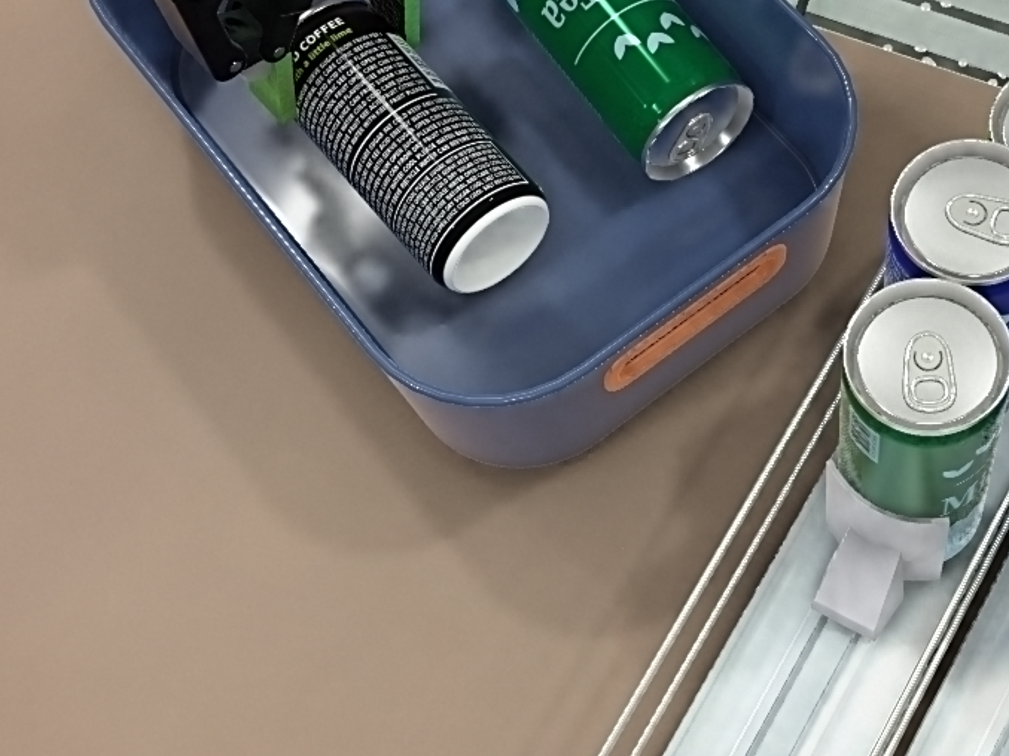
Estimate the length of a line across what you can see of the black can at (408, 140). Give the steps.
Real size ~ 5.2 cm
Edge pixels: (355, 190), (456, 97)
Size in the image = sqrt((456 - 355)**2 + (190 - 97)**2) = 137 px
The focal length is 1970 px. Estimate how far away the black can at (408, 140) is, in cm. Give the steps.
Distance from the camera = focal length * real size / size in the image = 1970 * 5.2 / 137 = 74.8 cm
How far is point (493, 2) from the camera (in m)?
0.823
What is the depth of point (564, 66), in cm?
77.1
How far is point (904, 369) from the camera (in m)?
0.599
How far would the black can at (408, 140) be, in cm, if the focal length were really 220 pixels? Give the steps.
Distance from the camera = focal length * real size / size in the image = 220 * 5.2 / 137 = 8.4 cm
